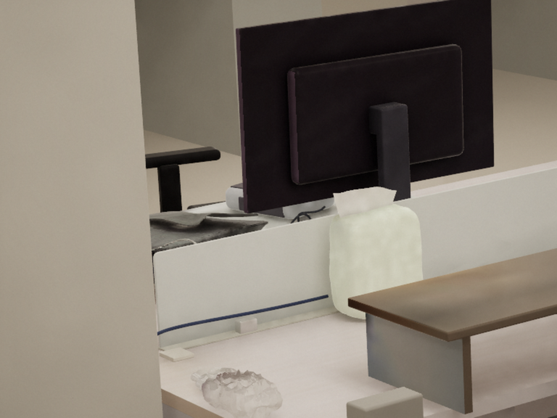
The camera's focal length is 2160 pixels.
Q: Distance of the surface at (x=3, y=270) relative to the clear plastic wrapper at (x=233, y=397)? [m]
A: Roughly 0.38 m.
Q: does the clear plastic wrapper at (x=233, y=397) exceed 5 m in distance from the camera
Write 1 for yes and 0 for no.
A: 0
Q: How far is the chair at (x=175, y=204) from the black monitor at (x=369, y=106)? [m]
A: Close to 1.45 m.
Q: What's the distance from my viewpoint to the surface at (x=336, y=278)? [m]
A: Around 3.65 m.
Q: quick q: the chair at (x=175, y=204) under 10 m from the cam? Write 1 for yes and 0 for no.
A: 1
